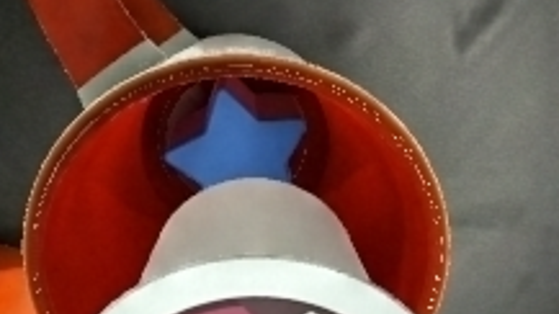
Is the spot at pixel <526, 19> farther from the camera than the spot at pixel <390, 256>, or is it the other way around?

spot at pixel <526, 19>

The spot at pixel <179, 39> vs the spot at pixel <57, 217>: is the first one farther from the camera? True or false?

true

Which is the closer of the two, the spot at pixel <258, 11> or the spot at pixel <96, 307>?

spot at pixel <96, 307>

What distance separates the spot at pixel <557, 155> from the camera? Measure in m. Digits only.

0.252

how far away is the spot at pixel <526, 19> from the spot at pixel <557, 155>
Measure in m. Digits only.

0.054

